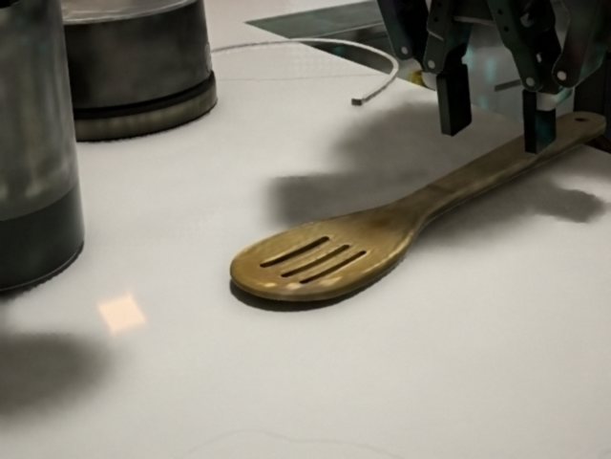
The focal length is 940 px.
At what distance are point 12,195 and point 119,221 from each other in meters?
0.09

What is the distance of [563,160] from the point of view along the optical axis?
1.805 feet

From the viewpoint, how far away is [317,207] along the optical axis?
1.659 ft

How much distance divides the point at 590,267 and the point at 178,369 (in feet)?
0.64

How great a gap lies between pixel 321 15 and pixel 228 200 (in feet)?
1.64

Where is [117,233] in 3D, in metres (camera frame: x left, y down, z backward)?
(0.097, 0.002, -0.487)

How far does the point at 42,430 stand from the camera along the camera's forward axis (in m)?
0.34

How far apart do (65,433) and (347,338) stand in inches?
4.61

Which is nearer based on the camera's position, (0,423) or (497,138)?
(0,423)

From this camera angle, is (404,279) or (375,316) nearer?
(375,316)

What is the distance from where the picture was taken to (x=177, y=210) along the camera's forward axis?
1.674ft

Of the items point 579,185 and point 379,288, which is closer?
point 379,288

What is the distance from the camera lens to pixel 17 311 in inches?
16.43

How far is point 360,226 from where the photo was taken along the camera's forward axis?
1.532 ft

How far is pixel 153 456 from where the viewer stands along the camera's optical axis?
320 millimetres

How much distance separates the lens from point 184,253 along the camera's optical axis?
1.514ft

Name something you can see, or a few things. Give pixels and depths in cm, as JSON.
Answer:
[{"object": "wooden spoon", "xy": [369, 242], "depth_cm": 45.2}]

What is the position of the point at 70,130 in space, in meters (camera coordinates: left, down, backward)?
(0.110, -0.046, -0.440)
